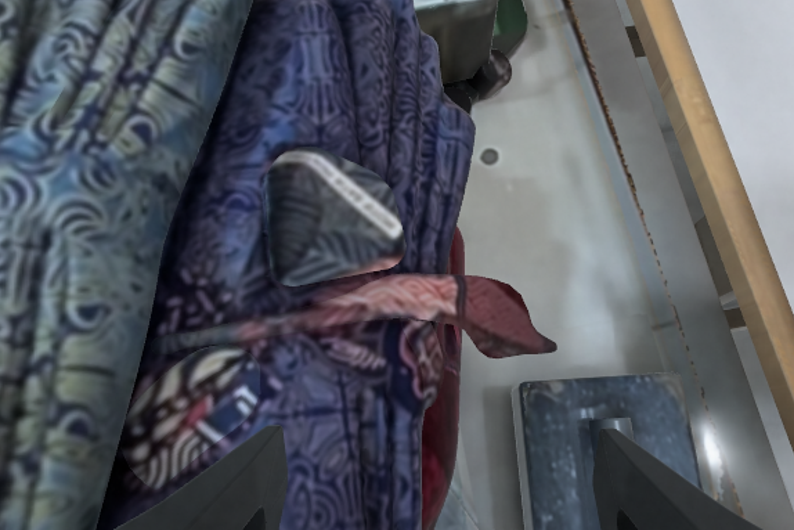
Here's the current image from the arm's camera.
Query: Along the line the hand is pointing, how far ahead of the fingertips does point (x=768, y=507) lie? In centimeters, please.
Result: around 18.1cm
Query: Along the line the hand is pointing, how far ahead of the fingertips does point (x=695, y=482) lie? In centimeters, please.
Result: around 15.9cm
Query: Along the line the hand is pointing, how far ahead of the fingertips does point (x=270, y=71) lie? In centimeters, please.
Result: around 13.6cm
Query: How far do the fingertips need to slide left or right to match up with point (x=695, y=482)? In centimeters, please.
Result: 14.5cm to the right
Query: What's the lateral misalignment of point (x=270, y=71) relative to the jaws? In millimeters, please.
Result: 64mm to the left
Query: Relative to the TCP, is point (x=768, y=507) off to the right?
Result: yes
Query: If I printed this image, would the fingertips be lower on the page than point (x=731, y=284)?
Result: yes
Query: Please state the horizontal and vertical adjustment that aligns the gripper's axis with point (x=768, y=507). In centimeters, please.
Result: 20.8cm to the right; 21.1cm down
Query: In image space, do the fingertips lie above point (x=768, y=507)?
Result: yes
